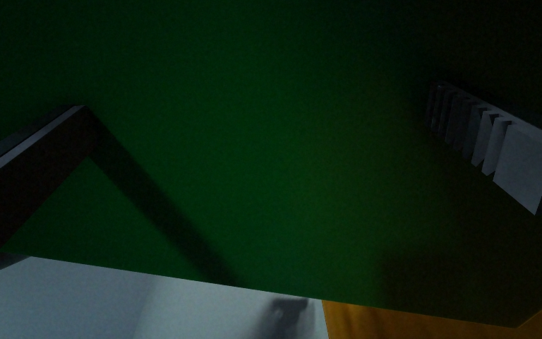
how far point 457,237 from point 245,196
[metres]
Approximately 0.081 m.
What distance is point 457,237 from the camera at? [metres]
That's 0.131 m.
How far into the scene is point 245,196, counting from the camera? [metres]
The depth is 0.114 m.
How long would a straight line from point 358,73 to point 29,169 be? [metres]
Somewhere around 0.078 m.
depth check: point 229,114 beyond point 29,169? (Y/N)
Y.
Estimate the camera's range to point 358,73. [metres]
Point 358,73 sits about 0.093 m away.
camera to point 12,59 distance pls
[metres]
Around 0.086 m.
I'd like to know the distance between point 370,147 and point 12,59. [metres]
They're about 0.097 m apart.
